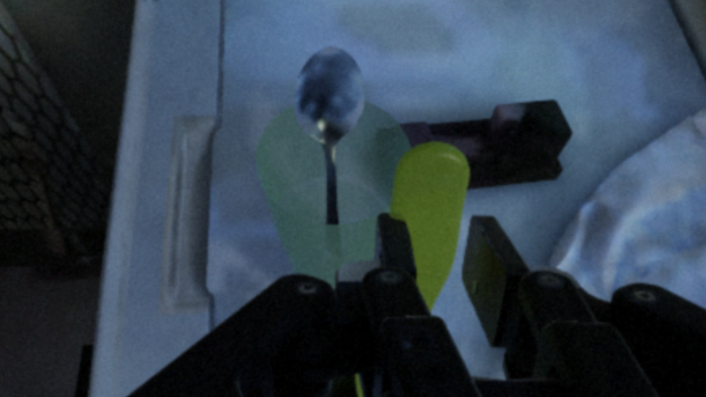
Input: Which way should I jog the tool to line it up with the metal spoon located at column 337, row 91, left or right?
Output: left
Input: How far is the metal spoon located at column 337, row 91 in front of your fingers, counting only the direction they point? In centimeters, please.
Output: 14.6
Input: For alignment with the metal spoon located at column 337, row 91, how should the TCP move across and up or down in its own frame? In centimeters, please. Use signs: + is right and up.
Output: -2.7, 1.6
